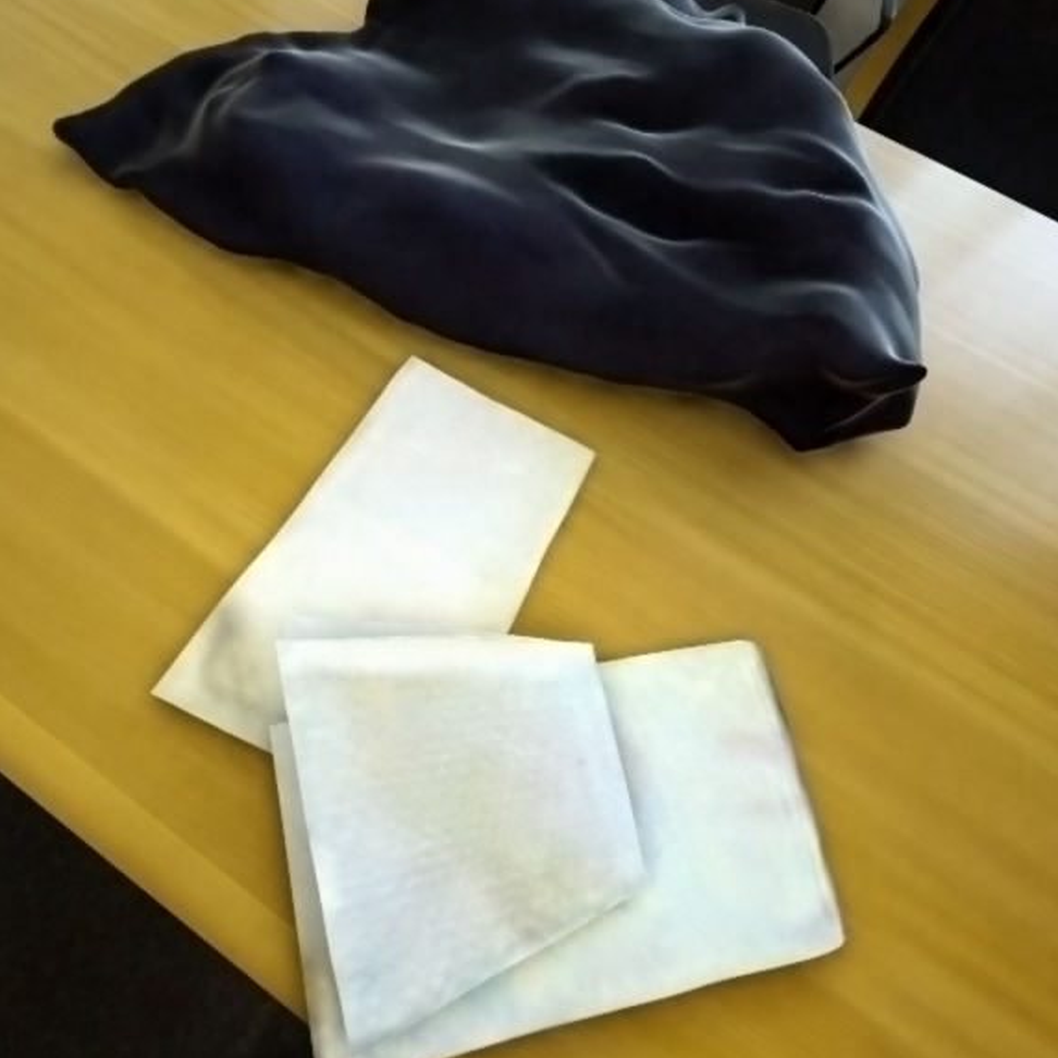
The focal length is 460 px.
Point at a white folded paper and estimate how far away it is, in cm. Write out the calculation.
Pixel: (417, 853)
Edges: (308, 837), (623, 775)
Apparent size = √((623 − 308)² + (837 − 775)²) = 321 px
Physical size ≈ 10.9 cm
Depth = focal length × physical size ÷ apparent size = 460 × 10.9 ÷ 321 = 15.6 cm
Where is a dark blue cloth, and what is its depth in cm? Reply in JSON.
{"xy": [581, 239], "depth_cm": 24.9}
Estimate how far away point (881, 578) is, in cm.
25.0
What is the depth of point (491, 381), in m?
0.264
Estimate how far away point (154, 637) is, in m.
0.189
